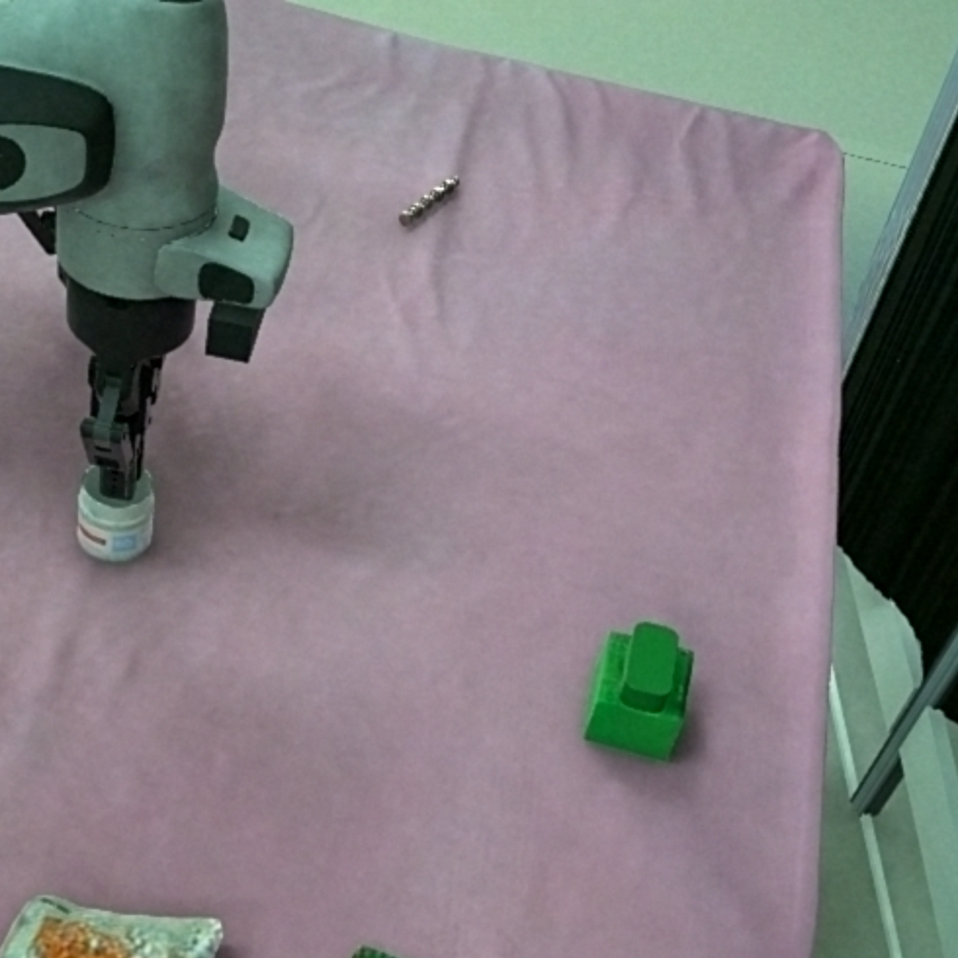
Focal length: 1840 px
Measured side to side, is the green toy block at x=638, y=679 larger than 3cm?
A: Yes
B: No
A
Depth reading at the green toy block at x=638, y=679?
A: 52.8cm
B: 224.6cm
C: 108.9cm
C
